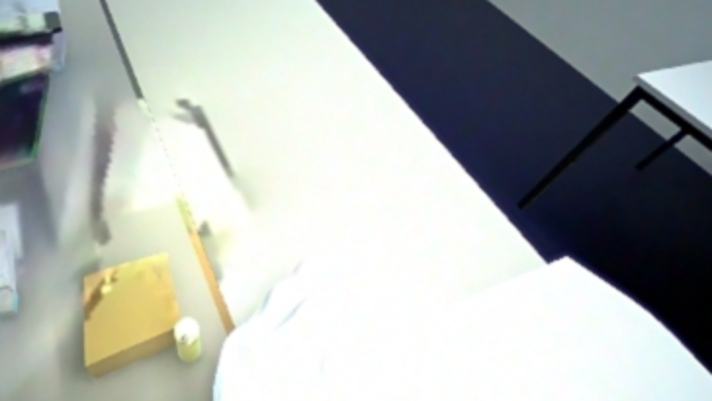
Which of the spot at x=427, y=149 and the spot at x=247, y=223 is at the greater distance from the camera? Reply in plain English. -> That's the spot at x=427, y=149.
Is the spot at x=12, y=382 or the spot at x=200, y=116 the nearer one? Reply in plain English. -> It looks like the spot at x=12, y=382 is nearer.
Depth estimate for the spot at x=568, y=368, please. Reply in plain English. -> About 811 mm from the camera.
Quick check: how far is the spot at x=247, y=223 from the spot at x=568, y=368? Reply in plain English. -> The distance is about 714 mm.
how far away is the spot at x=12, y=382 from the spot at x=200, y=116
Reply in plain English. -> 772 mm or so.
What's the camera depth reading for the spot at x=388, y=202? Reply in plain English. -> Maybe 1054 mm.
